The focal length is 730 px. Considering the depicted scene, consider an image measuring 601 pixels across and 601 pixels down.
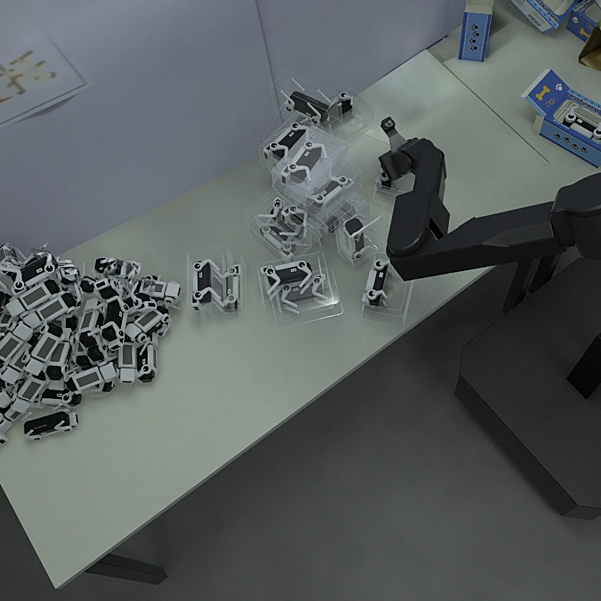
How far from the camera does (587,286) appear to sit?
7.390 ft

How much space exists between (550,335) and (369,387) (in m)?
0.610

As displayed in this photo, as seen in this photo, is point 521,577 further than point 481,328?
No

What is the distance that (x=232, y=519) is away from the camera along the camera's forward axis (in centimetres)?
232.9

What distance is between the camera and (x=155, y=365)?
1.749m

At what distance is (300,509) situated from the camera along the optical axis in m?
2.318

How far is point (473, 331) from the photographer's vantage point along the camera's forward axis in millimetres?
2497

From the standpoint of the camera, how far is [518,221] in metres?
1.320

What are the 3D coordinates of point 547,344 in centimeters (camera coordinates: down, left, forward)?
(13.4, -74.2, 219.0)

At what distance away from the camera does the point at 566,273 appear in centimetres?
227.6

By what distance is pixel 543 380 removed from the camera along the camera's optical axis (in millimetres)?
2147

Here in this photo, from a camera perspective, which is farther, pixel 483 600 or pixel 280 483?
pixel 280 483

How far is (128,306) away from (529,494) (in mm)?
1378

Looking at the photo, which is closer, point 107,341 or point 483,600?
point 107,341

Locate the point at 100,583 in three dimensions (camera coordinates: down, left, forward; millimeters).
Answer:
(898, 637, 2293)

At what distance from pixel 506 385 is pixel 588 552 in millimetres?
561

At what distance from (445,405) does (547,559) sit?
1.799 feet
